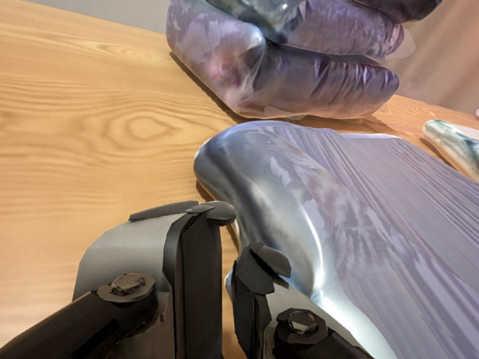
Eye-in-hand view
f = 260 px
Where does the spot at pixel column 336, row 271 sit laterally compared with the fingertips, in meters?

0.044 m to the right

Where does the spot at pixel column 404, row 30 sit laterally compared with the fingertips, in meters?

0.238 m to the right

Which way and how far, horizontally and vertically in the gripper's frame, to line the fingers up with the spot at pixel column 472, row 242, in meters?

0.157 m to the right; 0.022 m down

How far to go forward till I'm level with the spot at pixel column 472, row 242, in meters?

0.069 m

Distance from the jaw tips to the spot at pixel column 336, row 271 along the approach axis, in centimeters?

1.0 cm

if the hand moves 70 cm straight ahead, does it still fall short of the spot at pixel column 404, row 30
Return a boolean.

False

